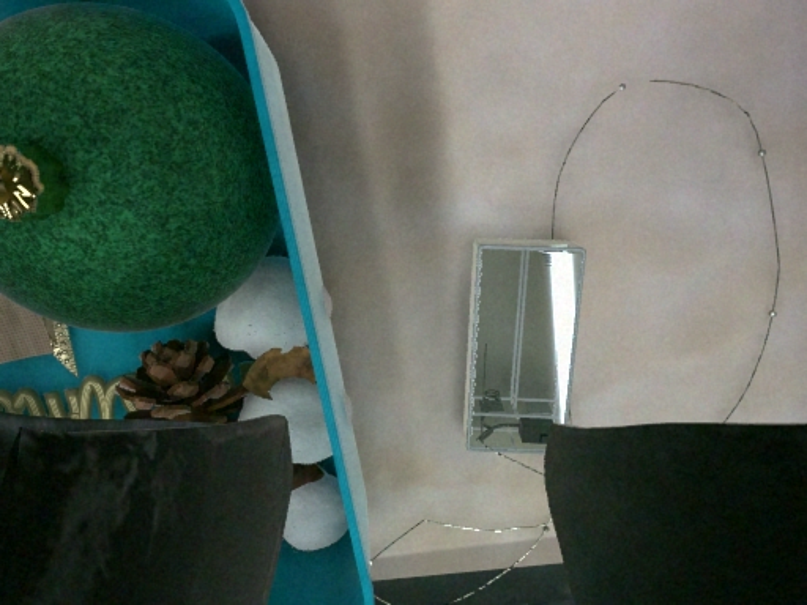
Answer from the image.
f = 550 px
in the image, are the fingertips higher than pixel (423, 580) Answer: Yes.
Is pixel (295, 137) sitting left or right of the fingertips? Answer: Pixel (295, 137)? left.
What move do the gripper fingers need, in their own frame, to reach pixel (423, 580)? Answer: 0.6 cm to the right, 15.2 cm down and 7.3 cm forward.
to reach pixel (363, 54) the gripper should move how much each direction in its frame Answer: Pixel (363, 54) is 1.5 cm to the left, 4.2 cm up and 11.7 cm forward.
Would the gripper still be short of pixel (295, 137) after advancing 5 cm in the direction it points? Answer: Yes.
